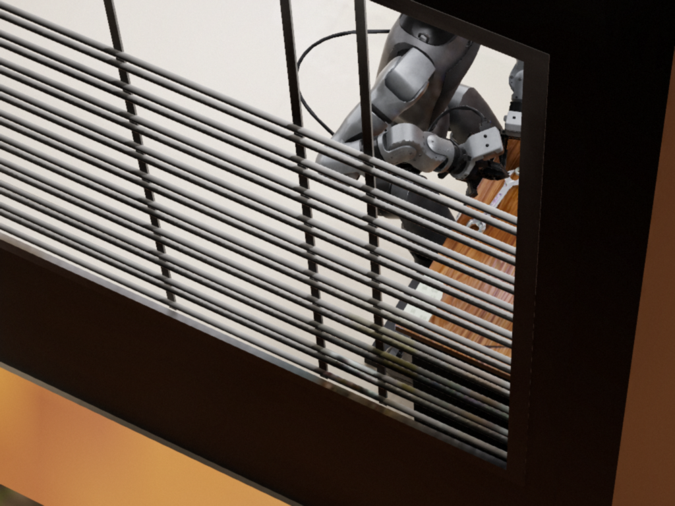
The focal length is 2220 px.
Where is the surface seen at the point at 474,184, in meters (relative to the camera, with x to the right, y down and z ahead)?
(0.243, -0.122, 3.950)

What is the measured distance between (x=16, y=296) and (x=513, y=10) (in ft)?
6.246

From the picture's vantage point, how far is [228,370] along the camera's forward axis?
14.169 ft

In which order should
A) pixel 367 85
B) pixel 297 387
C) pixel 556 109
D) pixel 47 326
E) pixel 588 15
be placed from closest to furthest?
pixel 588 15
pixel 556 109
pixel 367 85
pixel 297 387
pixel 47 326

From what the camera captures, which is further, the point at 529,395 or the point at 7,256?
the point at 7,256

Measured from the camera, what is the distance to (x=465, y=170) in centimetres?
392.5

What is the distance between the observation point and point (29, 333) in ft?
15.360

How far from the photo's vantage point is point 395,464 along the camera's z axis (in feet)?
14.031

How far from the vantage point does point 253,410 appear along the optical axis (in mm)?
4414

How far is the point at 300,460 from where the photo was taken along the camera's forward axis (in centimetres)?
449.6

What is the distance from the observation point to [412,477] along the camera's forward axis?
14.066ft

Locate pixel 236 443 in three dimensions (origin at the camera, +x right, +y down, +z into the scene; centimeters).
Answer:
(-20.9, 39.3, 459.3)

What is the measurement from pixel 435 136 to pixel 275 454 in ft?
3.064

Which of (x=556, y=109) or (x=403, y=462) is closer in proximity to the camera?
(x=556, y=109)

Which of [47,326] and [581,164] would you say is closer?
[581,164]

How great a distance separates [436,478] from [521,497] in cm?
19.8

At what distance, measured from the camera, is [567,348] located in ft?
11.731

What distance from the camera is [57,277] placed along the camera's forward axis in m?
4.376

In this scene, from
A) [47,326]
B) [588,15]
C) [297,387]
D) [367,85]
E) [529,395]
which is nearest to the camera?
[588,15]

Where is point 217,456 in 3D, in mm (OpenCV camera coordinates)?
(-255, 432, 4708)

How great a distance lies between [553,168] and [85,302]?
1487mm

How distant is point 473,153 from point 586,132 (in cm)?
85.1

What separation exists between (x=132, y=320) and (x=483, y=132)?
865 mm
